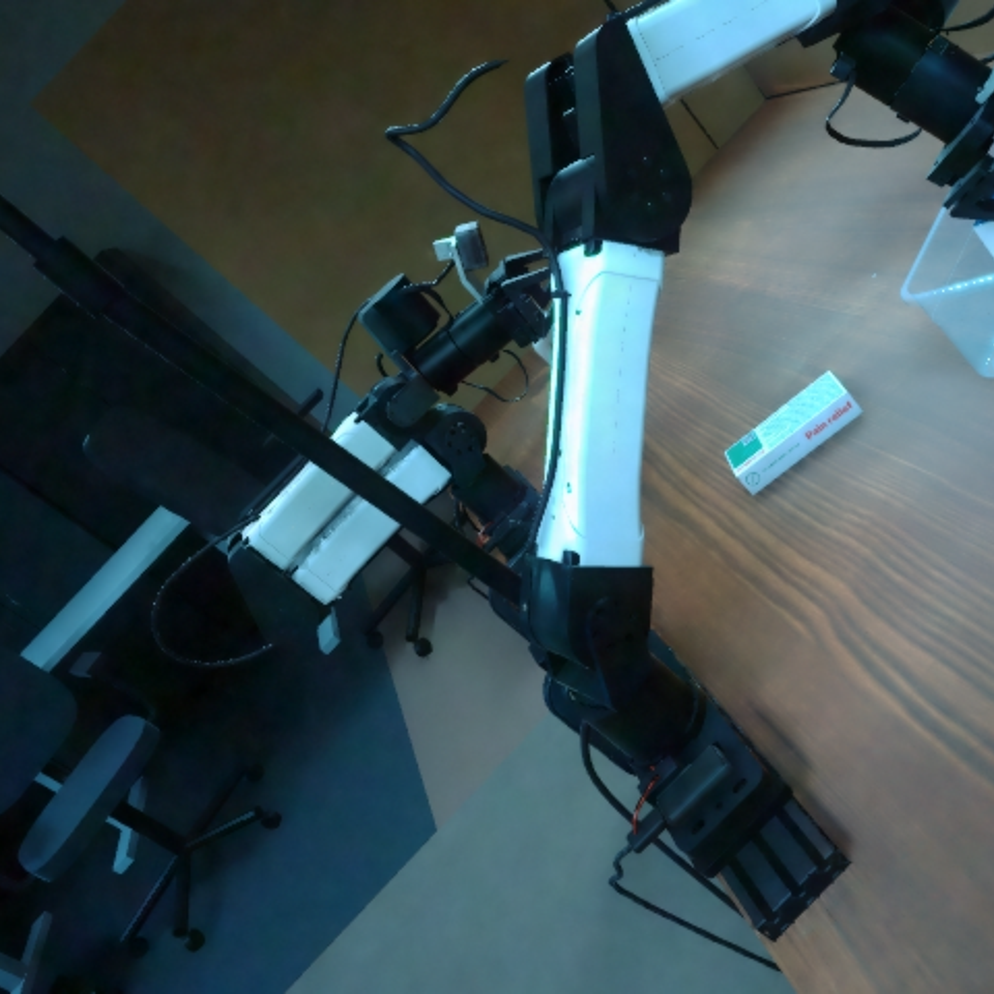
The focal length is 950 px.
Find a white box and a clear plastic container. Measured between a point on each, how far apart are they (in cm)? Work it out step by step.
White box: pixel (798, 433), depth ≈ 81.6 cm
Clear plastic container: pixel (988, 307), depth ≈ 65.6 cm
Gap in the image plane ≈ 12.0 cm
Depth gap = 81.6 − 65.6 = 16.0 cm
Total distance = √(gap in the image plane² + depth gap²) = √(12.0² + 16.0²) = 20.0 cm
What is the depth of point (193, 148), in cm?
134.2
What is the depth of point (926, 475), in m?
0.70
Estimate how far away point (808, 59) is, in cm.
141.5
